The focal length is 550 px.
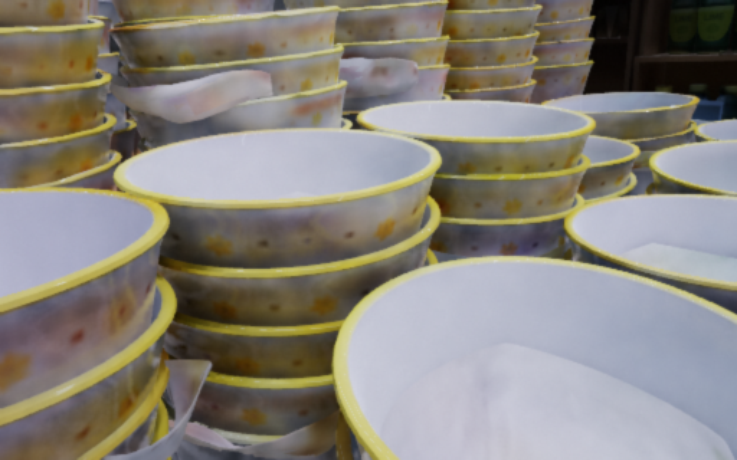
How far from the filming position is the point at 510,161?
0.24 meters

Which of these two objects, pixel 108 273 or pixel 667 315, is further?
pixel 667 315

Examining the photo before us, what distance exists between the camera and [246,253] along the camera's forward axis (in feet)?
0.55

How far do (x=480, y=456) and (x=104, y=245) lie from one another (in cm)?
13.8

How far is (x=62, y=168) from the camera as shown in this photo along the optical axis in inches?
8.74

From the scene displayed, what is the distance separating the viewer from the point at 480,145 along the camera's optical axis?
233mm

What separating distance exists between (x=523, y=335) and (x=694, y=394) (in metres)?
0.05

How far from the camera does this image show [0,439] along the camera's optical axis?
0.10 metres

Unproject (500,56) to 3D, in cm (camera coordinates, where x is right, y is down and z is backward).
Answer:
(10.5, -13.9, -44.2)

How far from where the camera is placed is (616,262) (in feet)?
0.63

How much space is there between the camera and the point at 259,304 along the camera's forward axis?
6.72 inches

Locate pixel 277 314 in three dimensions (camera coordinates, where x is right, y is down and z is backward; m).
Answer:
(-0.029, 0.026, -0.173)

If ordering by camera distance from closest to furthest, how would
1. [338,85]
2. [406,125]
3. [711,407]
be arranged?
[711,407]
[338,85]
[406,125]

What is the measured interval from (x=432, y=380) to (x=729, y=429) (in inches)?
3.34

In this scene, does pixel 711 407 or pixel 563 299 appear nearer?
pixel 711 407

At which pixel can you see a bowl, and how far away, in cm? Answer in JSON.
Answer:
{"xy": [186, 384], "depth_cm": 16.0}

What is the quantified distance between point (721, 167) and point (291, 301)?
0.32 m

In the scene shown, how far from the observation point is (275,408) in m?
0.18
